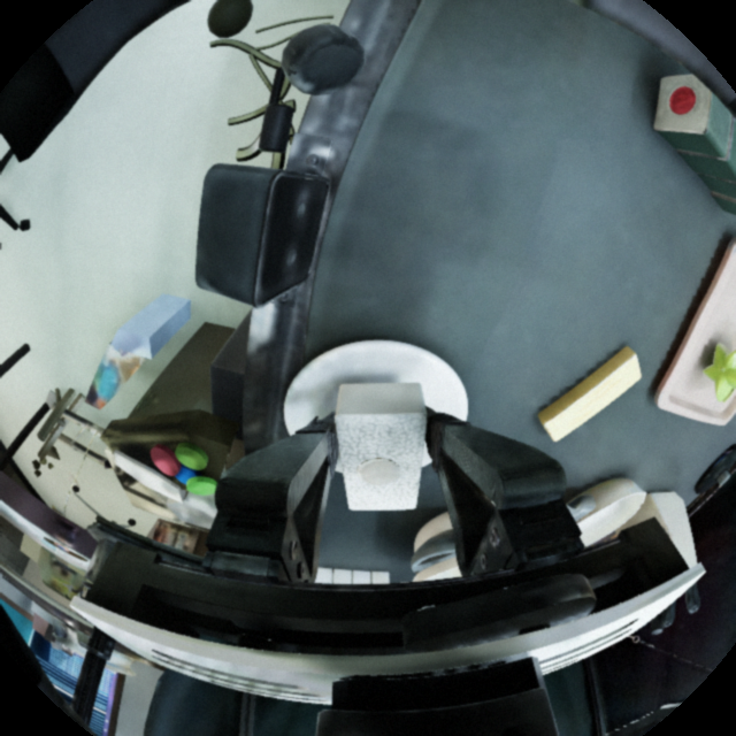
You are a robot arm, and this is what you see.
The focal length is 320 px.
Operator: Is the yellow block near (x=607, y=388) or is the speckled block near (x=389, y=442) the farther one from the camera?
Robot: yellow block
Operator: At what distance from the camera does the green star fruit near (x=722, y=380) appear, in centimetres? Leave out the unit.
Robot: 12.9
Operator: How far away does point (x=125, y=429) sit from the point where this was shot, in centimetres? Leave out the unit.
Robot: 39.5
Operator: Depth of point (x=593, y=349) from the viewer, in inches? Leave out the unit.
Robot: 6.0
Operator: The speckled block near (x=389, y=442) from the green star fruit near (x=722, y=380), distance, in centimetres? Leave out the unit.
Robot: 26.0
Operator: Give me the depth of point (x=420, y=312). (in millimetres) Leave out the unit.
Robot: 143
